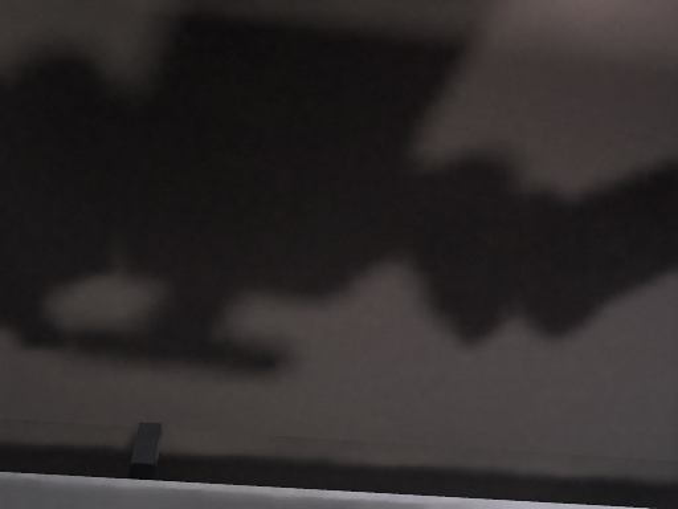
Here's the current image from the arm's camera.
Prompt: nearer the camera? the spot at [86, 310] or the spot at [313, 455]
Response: spot at [86, 310]

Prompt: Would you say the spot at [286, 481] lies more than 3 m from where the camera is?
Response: nope

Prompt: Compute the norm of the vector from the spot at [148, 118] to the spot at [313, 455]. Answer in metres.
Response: 0.718

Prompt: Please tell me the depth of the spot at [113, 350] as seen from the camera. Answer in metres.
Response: 1.165

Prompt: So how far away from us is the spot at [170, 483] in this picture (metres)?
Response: 1.134

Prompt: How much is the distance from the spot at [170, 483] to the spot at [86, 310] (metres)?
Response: 0.275

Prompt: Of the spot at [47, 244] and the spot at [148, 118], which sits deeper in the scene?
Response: spot at [47, 244]

